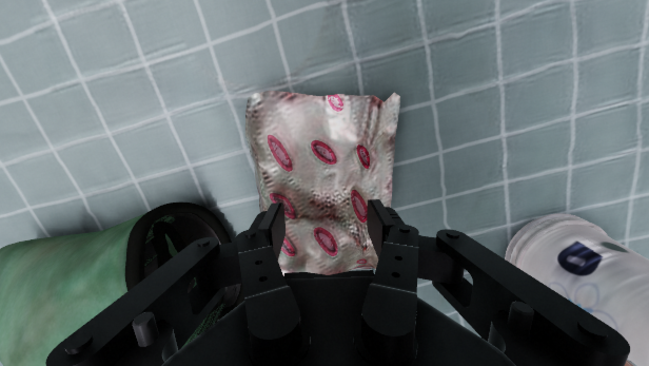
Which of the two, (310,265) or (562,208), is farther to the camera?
(562,208)

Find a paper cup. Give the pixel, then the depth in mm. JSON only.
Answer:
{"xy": [539, 228], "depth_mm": 207}

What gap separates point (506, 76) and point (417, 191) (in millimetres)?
101

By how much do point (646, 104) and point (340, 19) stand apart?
0.751 ft

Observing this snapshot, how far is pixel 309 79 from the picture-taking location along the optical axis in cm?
18.0

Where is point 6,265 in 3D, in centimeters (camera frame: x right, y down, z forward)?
(-22.2, 5.7, 17.3)

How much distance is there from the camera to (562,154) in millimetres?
199

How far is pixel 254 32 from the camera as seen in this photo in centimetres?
17.1

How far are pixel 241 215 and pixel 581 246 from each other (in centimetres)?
25.1

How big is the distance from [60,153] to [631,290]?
392 mm

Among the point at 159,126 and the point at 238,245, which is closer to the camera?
the point at 238,245

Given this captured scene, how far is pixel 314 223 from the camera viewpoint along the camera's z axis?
0.605 ft

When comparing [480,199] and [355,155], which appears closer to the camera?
[355,155]

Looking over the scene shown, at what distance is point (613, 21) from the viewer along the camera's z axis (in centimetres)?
17.2

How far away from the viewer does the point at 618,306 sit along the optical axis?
0.15m

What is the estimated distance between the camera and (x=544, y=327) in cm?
6.7

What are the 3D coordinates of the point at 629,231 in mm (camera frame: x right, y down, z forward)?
(256, 40, 221)

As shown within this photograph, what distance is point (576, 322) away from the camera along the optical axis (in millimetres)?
65
